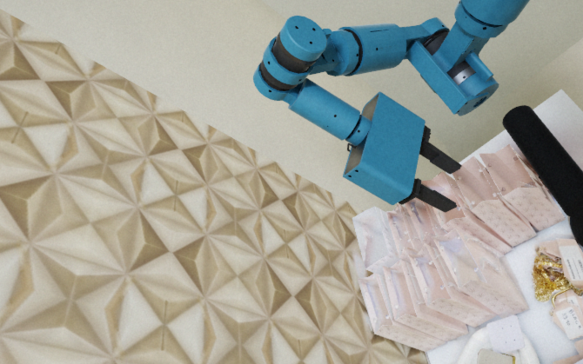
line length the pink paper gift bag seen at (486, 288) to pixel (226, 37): 80.4 cm
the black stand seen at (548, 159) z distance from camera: 54.9 cm
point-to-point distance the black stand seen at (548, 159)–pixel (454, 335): 40.0 cm
